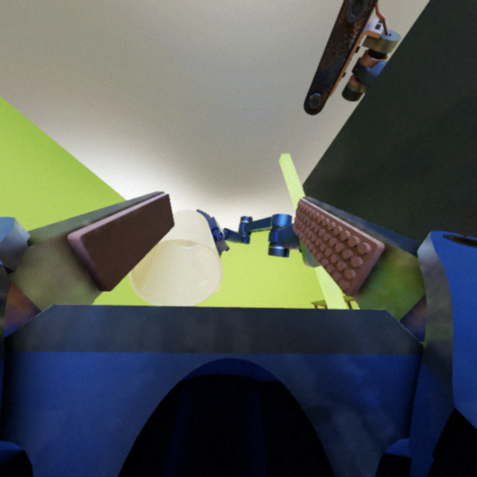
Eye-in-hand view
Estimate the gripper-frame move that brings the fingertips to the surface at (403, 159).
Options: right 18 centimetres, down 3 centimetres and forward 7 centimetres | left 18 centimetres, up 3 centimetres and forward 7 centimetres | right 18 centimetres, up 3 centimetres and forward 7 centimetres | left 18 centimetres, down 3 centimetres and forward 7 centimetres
right 18 centimetres, up 3 centimetres and forward 7 centimetres
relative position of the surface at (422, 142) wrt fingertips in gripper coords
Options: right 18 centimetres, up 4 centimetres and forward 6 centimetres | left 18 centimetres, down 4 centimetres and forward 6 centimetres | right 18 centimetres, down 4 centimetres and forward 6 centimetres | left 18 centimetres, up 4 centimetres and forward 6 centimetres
right 18 centimetres, up 4 centimetres and forward 6 centimetres
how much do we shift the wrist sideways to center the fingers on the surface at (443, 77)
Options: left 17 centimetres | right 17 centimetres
right 17 centimetres
